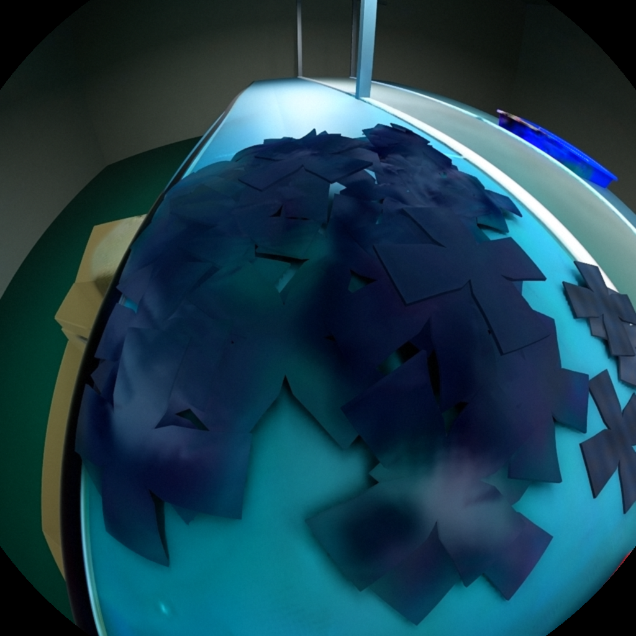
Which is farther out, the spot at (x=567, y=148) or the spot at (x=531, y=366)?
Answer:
spot at (x=567, y=148)
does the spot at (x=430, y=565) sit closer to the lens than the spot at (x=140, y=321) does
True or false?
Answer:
true
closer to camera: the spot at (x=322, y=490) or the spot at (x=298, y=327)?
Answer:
spot at (x=322, y=490)
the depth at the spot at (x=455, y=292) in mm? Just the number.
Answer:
109
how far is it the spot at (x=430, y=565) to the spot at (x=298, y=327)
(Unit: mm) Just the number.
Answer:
117
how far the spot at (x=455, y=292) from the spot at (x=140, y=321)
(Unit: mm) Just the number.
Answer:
149
